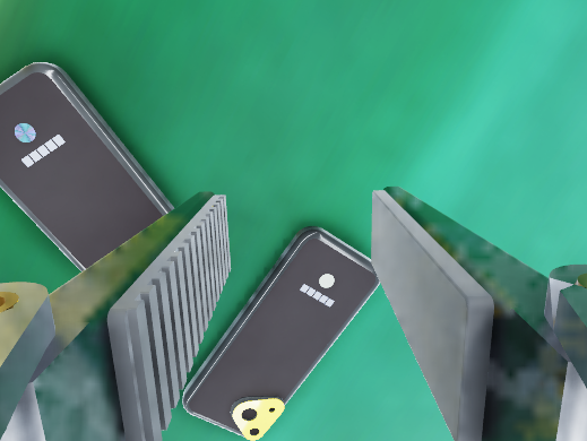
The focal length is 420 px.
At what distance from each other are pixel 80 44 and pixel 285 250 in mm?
117

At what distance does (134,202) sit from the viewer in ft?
0.57

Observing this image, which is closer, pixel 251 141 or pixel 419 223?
pixel 419 223

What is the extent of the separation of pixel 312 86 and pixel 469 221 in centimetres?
10.1

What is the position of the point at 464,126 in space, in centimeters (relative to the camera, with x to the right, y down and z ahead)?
(7.8, -4.3, 18.8)

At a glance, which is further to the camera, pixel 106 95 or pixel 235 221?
pixel 235 221

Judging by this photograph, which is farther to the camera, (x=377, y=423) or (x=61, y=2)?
(x=377, y=423)

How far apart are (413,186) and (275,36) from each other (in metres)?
0.09

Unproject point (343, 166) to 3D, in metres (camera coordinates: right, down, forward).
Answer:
(0.023, -0.024, 0.188)

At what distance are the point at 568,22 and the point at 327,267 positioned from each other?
0.15 metres

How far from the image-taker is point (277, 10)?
164 millimetres

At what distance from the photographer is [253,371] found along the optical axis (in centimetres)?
20.7

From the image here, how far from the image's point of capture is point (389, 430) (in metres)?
0.24

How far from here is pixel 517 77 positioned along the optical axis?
0.601 ft

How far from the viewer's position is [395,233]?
83 millimetres

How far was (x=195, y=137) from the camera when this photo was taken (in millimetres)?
176

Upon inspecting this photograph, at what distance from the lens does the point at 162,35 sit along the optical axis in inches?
6.40
